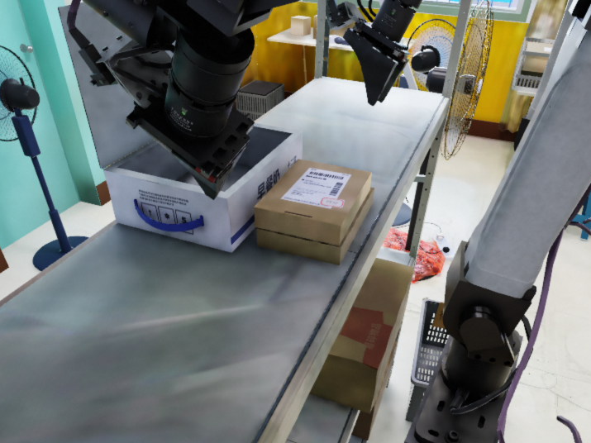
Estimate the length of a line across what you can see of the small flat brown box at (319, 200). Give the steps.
Actual span: about 13.7 cm
Edge pixels: (269, 190), (358, 209)
Span in the image = sqrt((358 - 269)^2 + (209 - 190)^2) = 91 px
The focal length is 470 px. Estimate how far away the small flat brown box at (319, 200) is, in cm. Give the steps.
Distance = focal length * actual span / span in the image = 470 * 13.7 / 91 = 70.8 cm
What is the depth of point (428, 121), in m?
1.164
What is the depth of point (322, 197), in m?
0.703
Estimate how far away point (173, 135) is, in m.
0.433
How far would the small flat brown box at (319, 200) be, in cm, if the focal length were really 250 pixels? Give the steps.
Distance = focal length * actual span / span in the image = 250 * 13.7 / 91 = 37.6 cm
